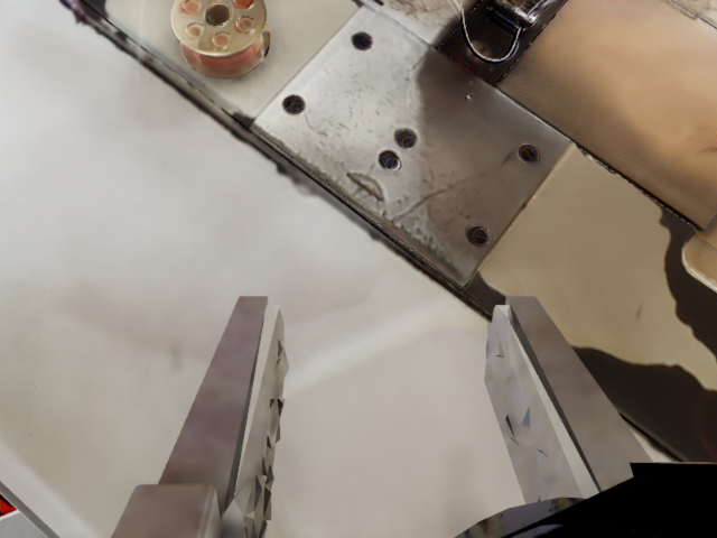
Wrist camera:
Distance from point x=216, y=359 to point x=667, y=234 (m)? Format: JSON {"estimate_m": 0.131}
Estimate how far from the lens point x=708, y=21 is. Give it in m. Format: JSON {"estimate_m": 0.173}
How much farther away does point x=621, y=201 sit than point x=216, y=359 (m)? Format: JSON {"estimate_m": 0.083}
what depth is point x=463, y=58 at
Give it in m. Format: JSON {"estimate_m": 0.166}
